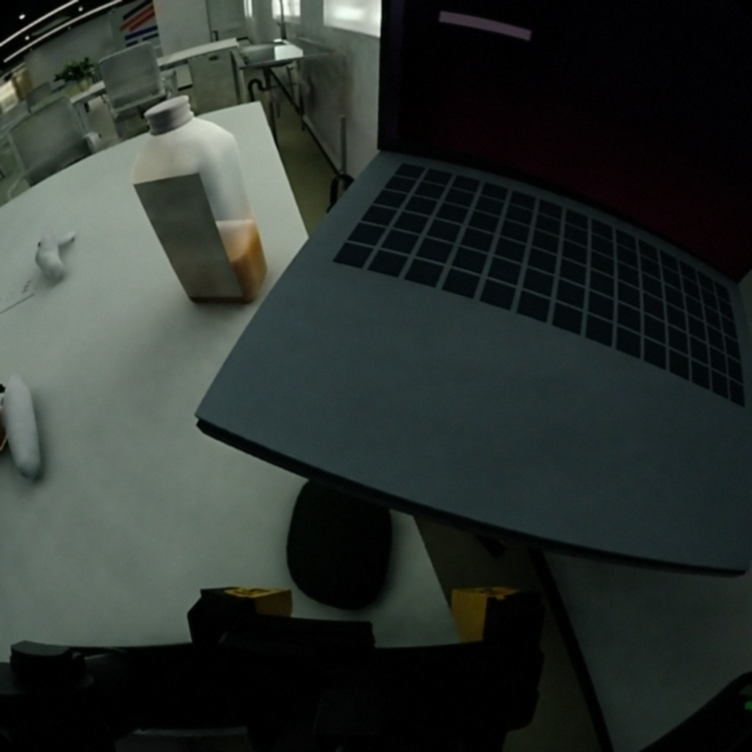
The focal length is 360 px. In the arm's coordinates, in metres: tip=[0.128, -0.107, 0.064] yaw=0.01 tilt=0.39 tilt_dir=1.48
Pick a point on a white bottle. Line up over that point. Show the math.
White bottle: at (223, 234)
Spot straight below the gripper: (370, 597)
Error right in the picture ≈ -0.132 m
Error up in the picture ≈ 0.269 m
Picture right, in the arm's axes = (cos(yaw), sin(yaw)) = (cos(0.01), sin(0.01)) = (1.000, 0.010)
Picture up, in the arm's axes = (-sin(yaw), cos(yaw)) = (-0.010, 1.000)
Move = error right × picture right + error up × picture up = -0.132 × (1.000, 0.010) + 0.269 × (-0.010, 1.000) = (-0.135, 0.268) m
Target = tip + move = (0.128, -0.107) + (-0.135, 0.268) = (-0.007, 0.161) m
Distance to move = √((-0.135)² + 0.268²) = 0.300 m
Already lined up (within 0.02 m)? 0.300 ≥ 0.02, so no
